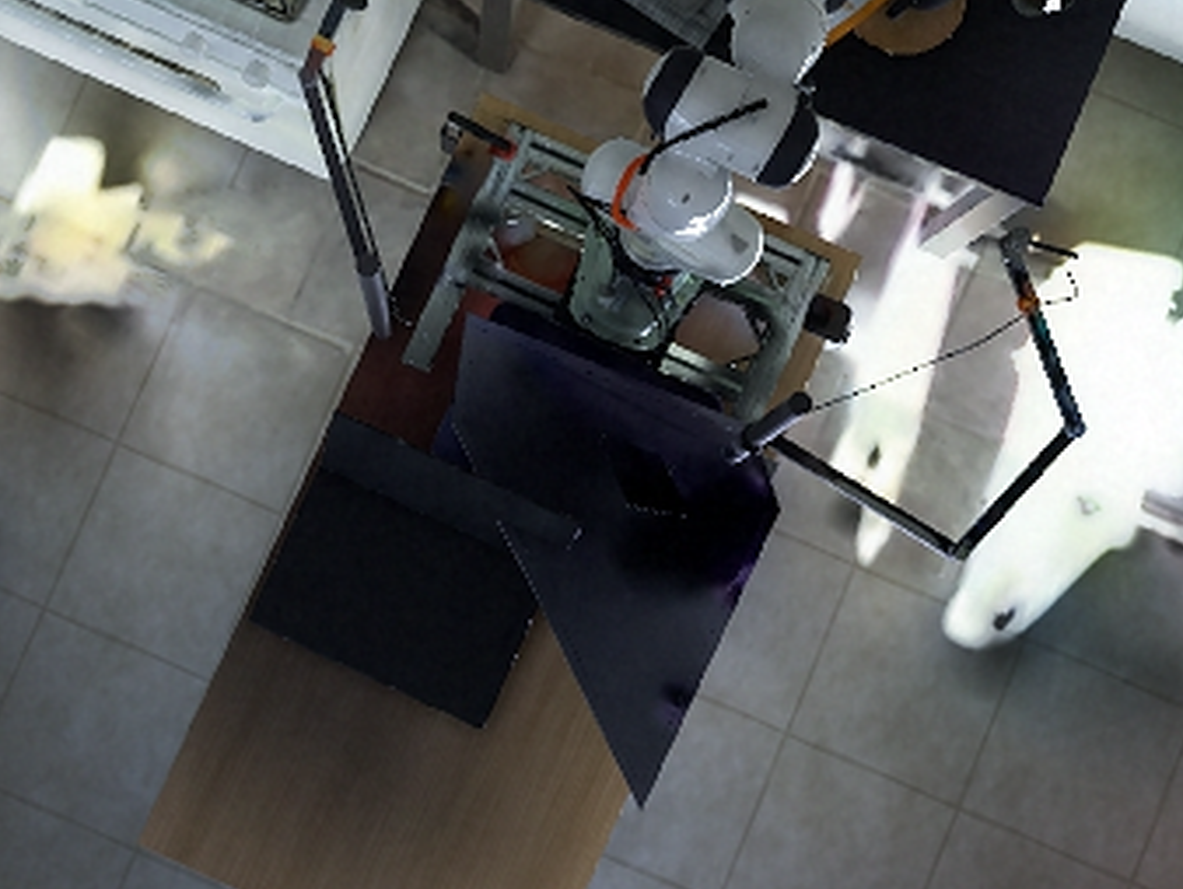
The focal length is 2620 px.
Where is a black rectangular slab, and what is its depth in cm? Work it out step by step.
Pixel: (418, 596)
Edges: (296, 518), (528, 624)
Apparent span = √((528 - 296)² + (624 - 518)²) = 255 px
Physical span ≈ 36.5 cm
Distance from the camera = focal length × physical span / apparent span = 2620 × 36.5 / 255 = 375.0 cm
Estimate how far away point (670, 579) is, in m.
3.630
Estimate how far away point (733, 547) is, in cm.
363.3
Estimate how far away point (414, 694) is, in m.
3.742
